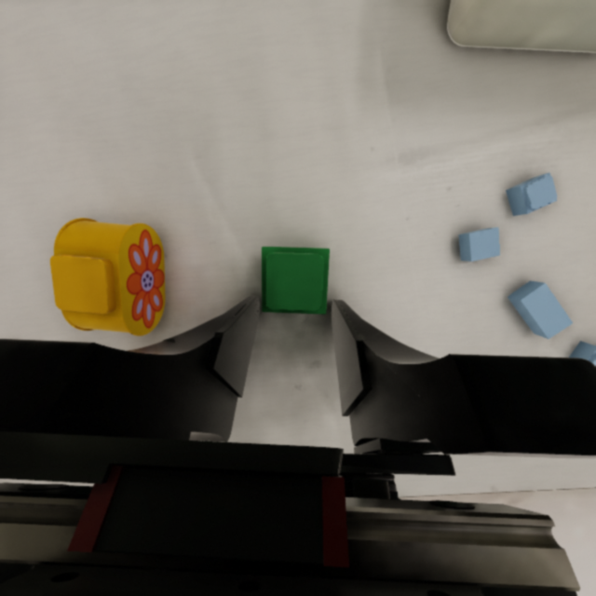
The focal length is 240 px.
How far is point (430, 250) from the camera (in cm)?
14.6
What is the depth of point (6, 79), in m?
0.135
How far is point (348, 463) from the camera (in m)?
0.070
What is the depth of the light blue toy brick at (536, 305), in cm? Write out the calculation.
Real size ≈ 3.4 cm
Edges: (523, 285), (556, 333)
Apparent size = √((556 - 523)² + (333 - 285)²) = 58 px
Depth = focal length × real size / apparent size = 240 × 3.4 / 58 = 14.1 cm
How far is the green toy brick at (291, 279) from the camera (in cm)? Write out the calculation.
Real size ≈ 3.2 cm
Edges: (261, 279), (327, 281)
Apparent size = √((327 - 261)² + (281 - 279)²) = 66 px
Depth = focal length × real size / apparent size = 240 × 3.2 / 66 = 11.6 cm
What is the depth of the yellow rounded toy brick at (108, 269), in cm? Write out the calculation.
Real size ≈ 5.7 cm
Edges: (102, 330), (113, 223)
Apparent size = √((113 - 102)² + (330 - 223)²) = 108 px
Depth = focal length × real size / apparent size = 240 × 5.7 / 108 = 12.7 cm
